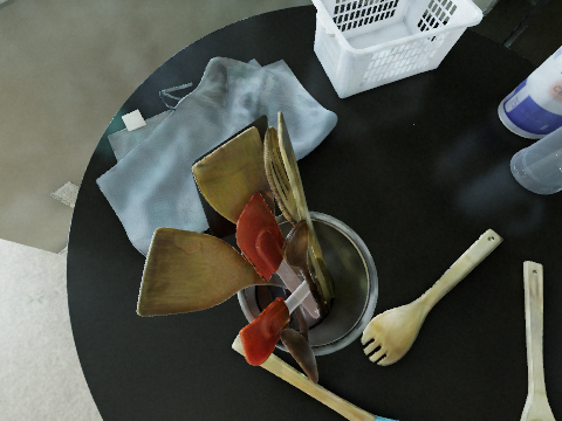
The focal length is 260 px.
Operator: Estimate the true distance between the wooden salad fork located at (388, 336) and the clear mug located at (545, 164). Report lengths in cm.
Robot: 39.0 cm
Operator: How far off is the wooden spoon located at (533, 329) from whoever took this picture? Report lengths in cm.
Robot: That's 40.6 cm.
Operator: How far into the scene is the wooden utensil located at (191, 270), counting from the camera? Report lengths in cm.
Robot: The depth is 20.4 cm.
